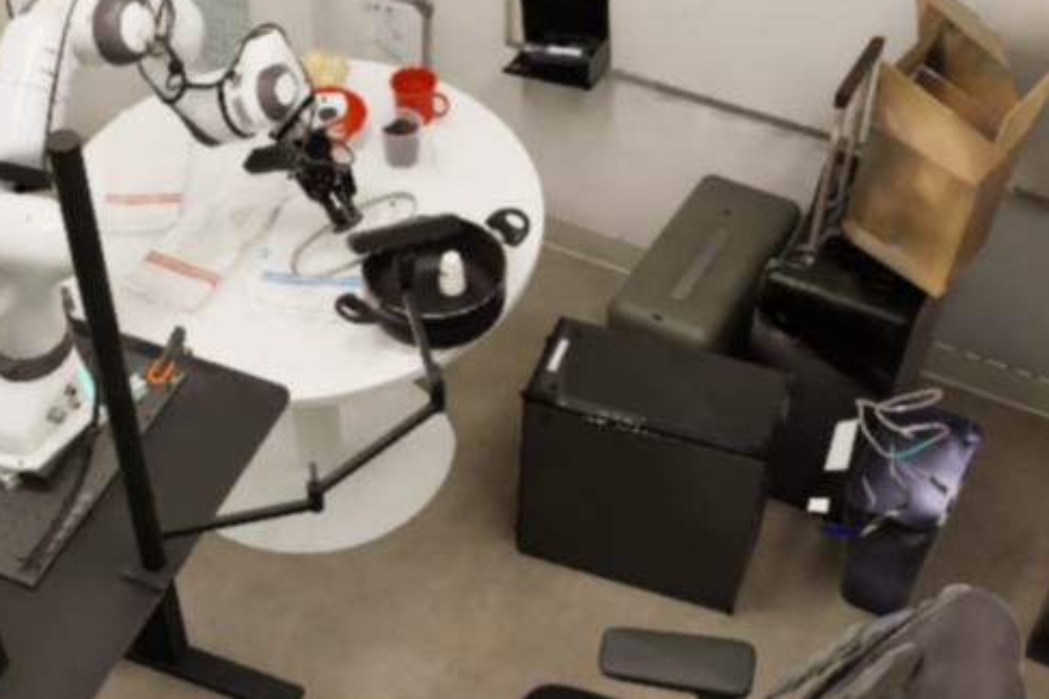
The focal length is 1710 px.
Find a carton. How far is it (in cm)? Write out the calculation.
Pixel: (922, 121)
Opposite edges: (877, 260), (987, 23)
Size in the image = sqrt((987 - 877)**2 + (260 - 23)**2) = 261 px
Real size ~ 43.6 cm
Distance from the camera = focal length * real size / size in the image = 1710 * 43.6 / 261 = 285.7 cm
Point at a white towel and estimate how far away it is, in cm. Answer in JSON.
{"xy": [216, 244], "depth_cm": 304.0}
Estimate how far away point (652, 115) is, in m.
3.58
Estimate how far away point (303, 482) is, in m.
3.60
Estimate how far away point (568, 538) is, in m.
3.35
